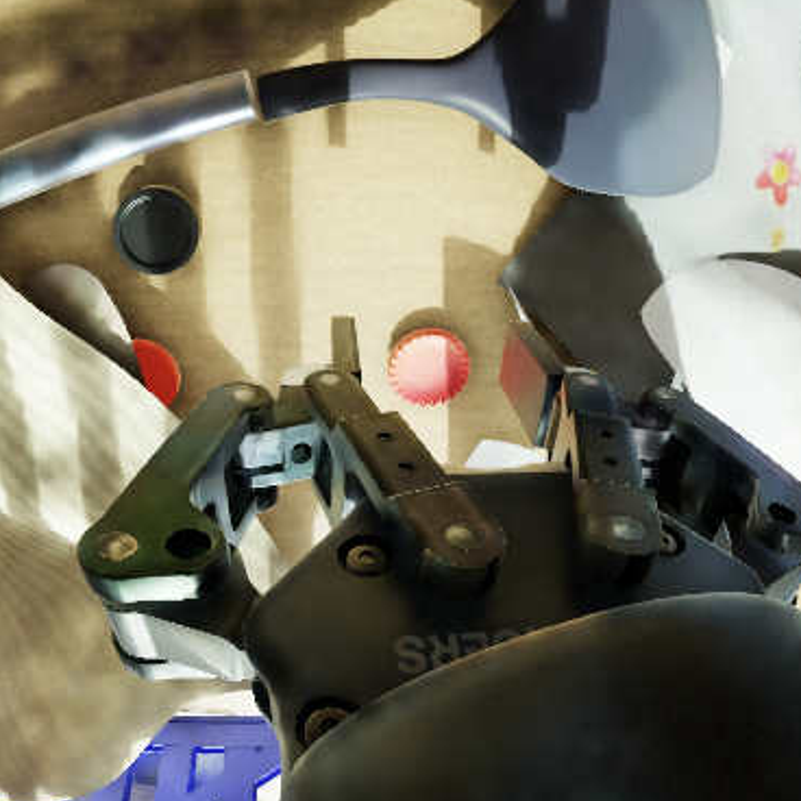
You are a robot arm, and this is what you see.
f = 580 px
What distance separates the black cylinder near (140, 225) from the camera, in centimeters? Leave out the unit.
18.6
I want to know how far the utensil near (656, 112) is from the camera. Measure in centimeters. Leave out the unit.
15.8
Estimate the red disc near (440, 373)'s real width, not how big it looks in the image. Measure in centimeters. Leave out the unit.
3.2
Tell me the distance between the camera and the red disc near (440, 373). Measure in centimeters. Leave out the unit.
22.1
